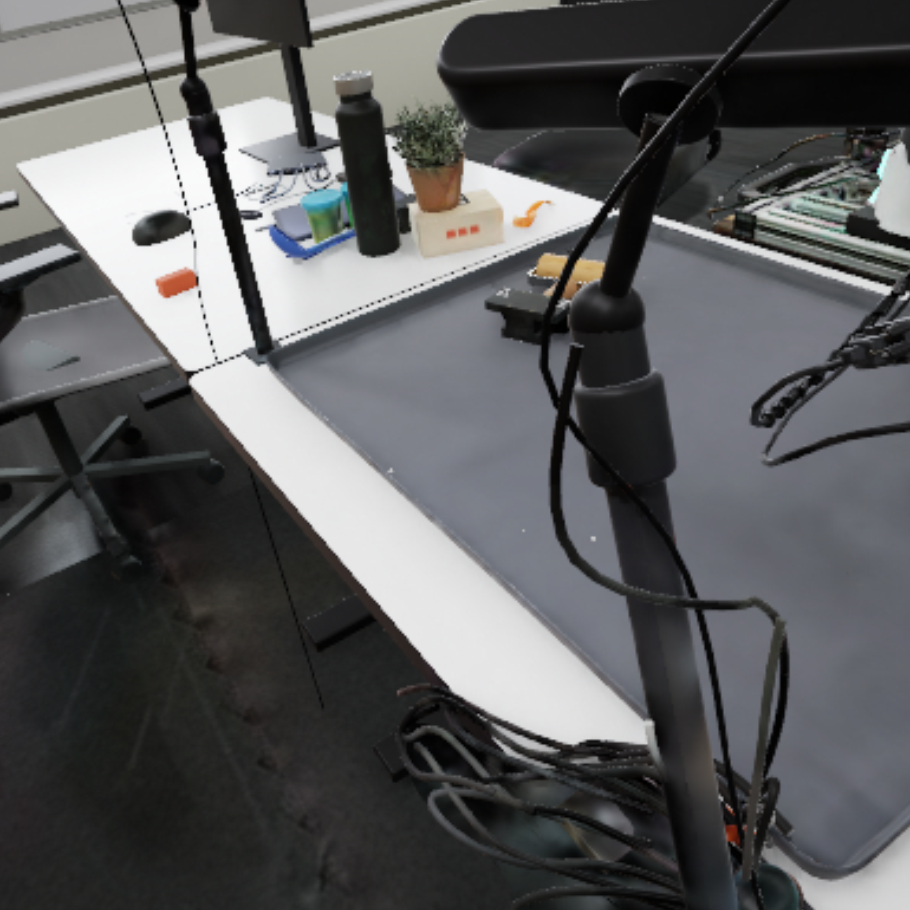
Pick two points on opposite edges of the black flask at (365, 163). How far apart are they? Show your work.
Physical span ≈ 24.2 cm
Endpoints: (355, 94), (380, 257)
Apparent span = √((380 − 355)² + (257 − 94)²) = 165 px
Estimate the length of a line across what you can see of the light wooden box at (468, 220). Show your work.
Physical span ≈ 14.6 cm
Endpoints: (411, 232), (502, 214)
Apparent span = √((502 − 411)² + (232 − 214)²) = 93 px
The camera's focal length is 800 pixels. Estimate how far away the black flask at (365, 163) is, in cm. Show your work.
Depth = focal length × physical span / apparent span = 800 × 24.2 / 165 = 117.3 cm
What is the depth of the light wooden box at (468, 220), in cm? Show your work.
Depth = focal length × physical span / apparent span = 800 × 14.6 / 93 = 125.6 cm
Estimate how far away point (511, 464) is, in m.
0.793
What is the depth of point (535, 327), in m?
0.968
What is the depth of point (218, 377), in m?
1.031
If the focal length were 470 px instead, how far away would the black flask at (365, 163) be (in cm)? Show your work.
Depth = focal length × physical span / apparent span = 470 × 24.2 / 165 = 68.9 cm
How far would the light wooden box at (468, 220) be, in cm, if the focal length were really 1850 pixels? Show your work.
Depth = focal length × physical span / apparent span = 1850 × 14.6 / 93 = 290.4 cm
